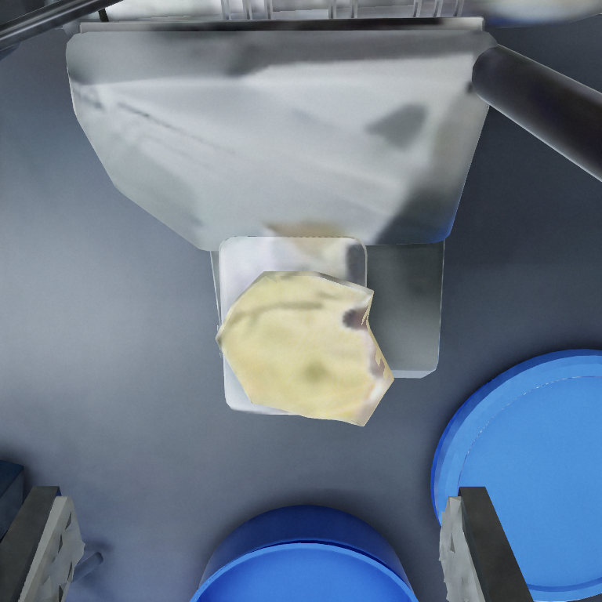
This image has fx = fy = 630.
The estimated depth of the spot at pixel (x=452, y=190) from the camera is 142 mm.
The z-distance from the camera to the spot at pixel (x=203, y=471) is 233 mm.
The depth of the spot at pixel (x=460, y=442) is 217 mm.
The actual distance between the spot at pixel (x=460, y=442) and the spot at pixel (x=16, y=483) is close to 158 mm.
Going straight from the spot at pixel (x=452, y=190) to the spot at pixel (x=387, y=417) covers 108 mm.
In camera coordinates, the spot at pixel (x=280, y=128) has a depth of 127 mm.
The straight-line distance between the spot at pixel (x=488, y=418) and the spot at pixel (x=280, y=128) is 134 mm.
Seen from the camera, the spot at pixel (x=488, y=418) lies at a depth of 215 mm.
